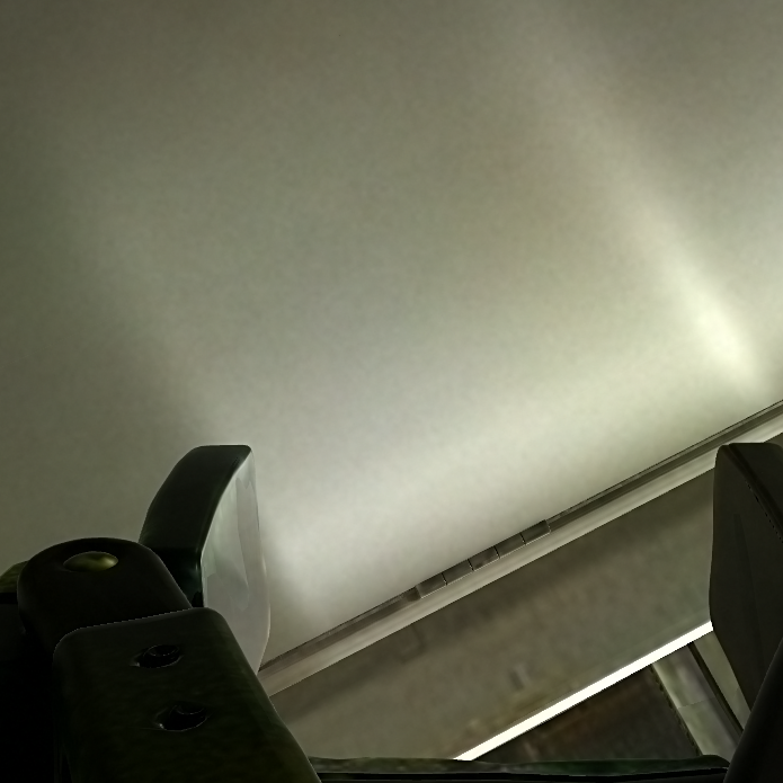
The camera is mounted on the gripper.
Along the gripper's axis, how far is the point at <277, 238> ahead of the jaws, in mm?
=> Approx. 263 mm
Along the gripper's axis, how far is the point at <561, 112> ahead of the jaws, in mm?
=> Approx. 291 mm
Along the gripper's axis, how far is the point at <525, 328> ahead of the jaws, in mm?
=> Approx. 442 mm
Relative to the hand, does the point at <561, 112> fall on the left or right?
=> Right
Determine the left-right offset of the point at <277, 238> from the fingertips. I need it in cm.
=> Left by 6 cm
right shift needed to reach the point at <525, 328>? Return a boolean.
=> True
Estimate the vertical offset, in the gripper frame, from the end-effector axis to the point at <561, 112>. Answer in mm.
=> Up by 26 mm
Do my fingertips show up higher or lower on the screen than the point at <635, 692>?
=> Higher
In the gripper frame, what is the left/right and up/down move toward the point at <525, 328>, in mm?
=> Right by 24 mm, down by 72 mm
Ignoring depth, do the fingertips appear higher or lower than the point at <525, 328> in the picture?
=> Lower
